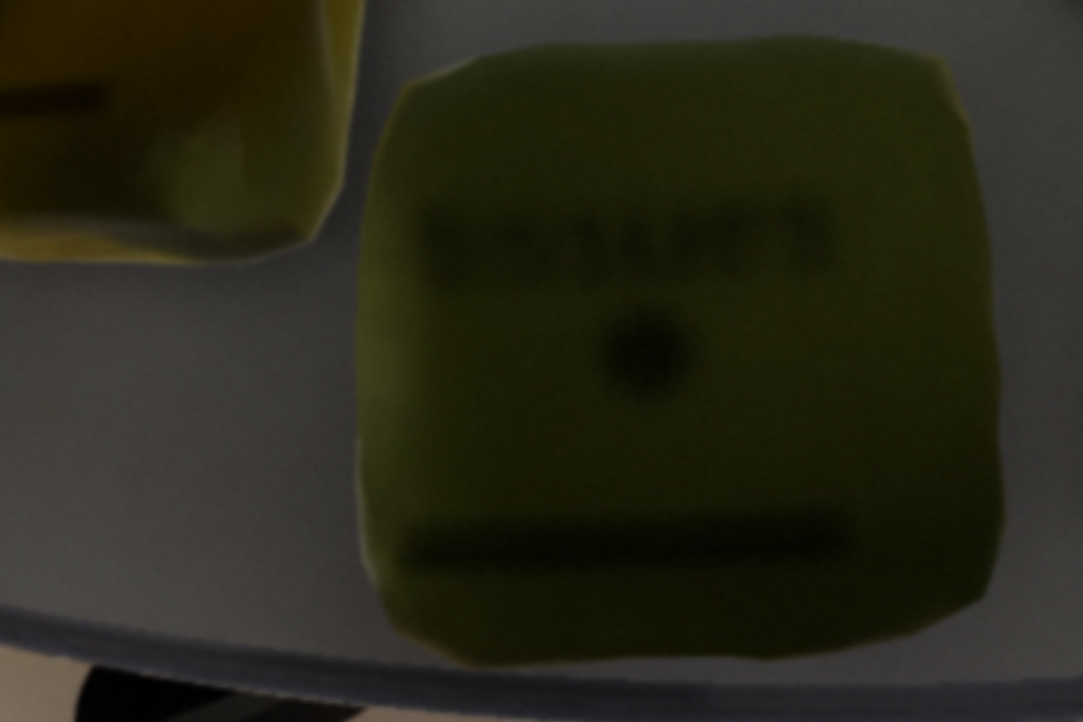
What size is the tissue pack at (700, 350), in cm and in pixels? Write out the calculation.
Real size ~ 10.0 cm
Edges: (355, 364), (995, 339)
Apparent size = sqrt((995 - 355)**2 + (364 - 339)**2) = 640 px
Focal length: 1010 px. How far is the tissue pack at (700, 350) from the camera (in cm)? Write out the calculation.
Distance = focal length * real size / apparent size = 1010 * 10.0 / 640 = 15.8 cm
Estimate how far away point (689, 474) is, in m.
0.145
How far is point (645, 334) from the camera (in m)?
0.151
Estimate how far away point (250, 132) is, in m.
0.164
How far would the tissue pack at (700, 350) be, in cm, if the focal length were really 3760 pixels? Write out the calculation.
Distance = focal length * real size / apparent size = 3760 * 10.0 / 640 = 58.8 cm
